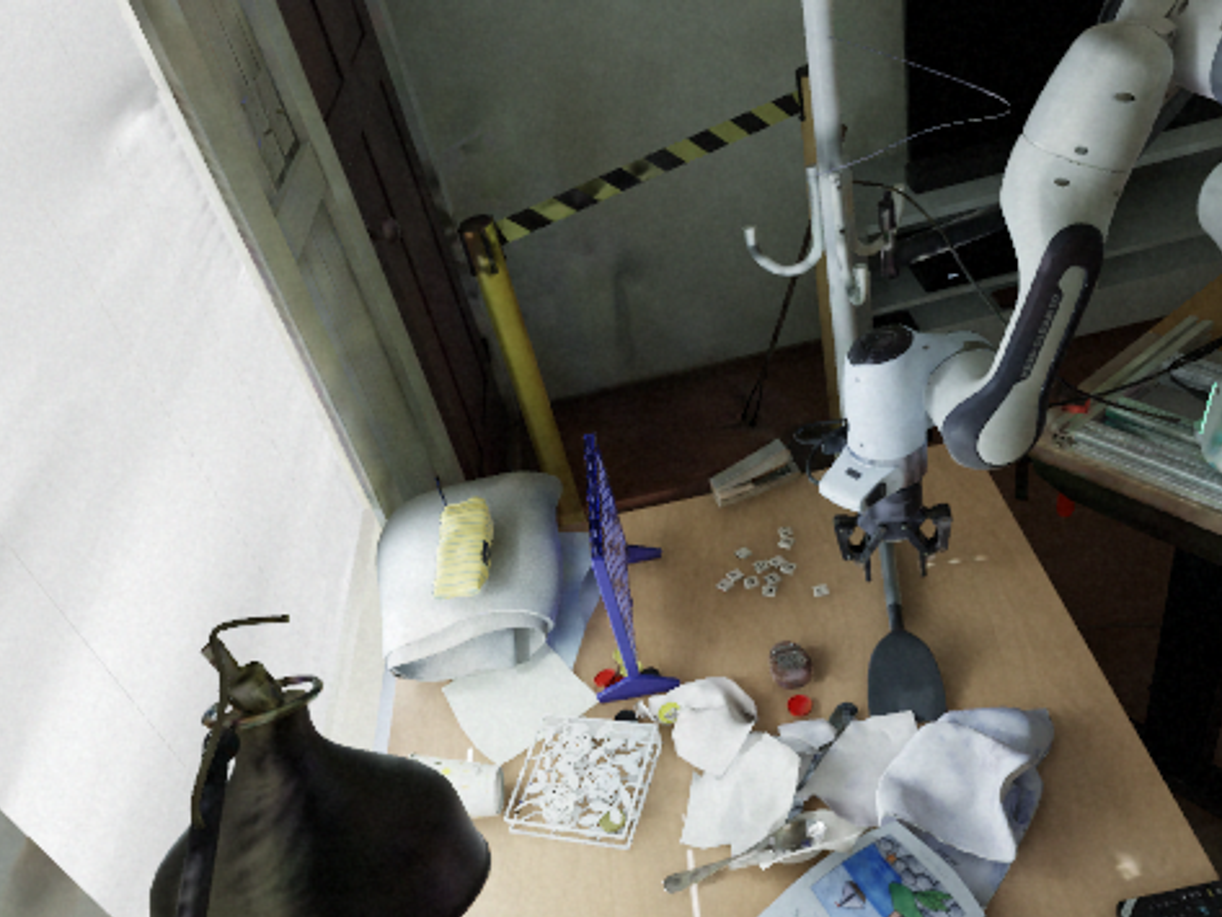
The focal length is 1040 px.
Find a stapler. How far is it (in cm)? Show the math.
Position in the image: (773, 466)
Edge pixels: (713, 495), (790, 457)
Apparent size = √((790 − 713)² + (495 − 457)²) = 86 px
True size ≈ 13.0 cm
Distance from the camera = focal length × true size ÷ apparent size = 1040 × 13.0 ÷ 86 = 157.2 cm
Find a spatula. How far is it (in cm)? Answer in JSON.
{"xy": [895, 672], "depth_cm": 126.3}
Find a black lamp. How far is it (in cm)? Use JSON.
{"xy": [329, 833], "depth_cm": 57.3}
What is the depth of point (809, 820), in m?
1.152
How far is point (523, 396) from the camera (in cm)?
217.5
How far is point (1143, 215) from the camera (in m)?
2.728
